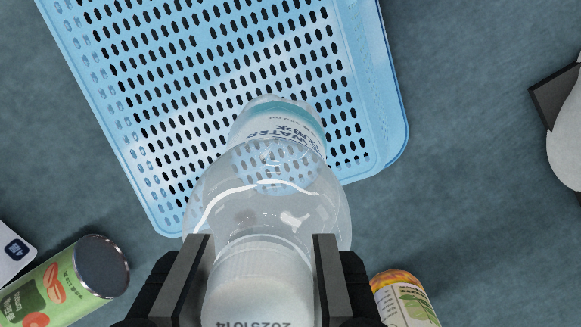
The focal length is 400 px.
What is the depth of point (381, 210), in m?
0.425
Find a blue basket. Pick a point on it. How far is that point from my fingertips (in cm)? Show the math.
Where the fingertips would meet: at (261, 272), depth ≈ 11.7 cm
Blue basket: at (383, 151), depth ≈ 29.9 cm
Ahead = object depth - fingertip depth = 29.9 - 11.7 = 18.2 cm
Right of the fingertips ≈ 7.8 cm
Down from the fingertips ≈ -4.1 cm
Straight-line distance = √(ahead² + right² + down²) = √(18.2² + 7.8² + (-4.1)²) = 20.2 cm
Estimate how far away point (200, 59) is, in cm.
37.0
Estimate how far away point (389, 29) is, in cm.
36.1
